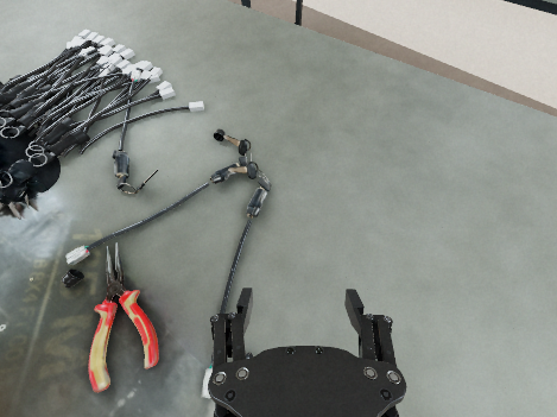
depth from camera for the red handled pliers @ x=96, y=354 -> 26.8 centimeters
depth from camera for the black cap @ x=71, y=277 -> 30.5 centimeters
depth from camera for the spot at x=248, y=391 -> 9.9 centimeters
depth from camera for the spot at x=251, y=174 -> 38.2 centimeters
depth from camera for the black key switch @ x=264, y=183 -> 37.0 centimeters
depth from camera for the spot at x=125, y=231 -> 34.3 centimeters
